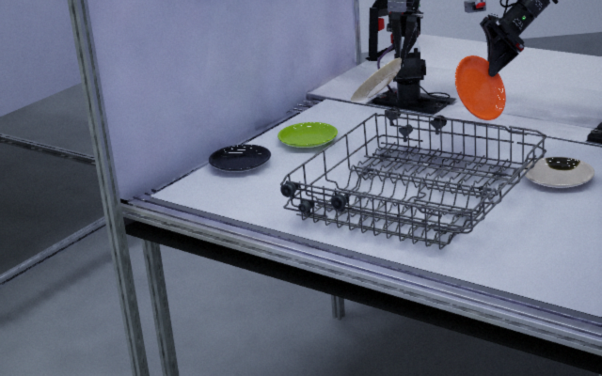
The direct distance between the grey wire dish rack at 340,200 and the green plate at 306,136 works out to 2 ft.
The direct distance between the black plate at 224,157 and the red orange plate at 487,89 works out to 2 ft.
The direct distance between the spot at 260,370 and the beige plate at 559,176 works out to 4 ft.
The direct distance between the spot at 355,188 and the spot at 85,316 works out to 5 ft.
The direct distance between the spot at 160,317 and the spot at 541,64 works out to 4 ft.
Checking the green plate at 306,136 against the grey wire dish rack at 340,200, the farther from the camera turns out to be the green plate.
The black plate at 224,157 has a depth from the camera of 8 ft.
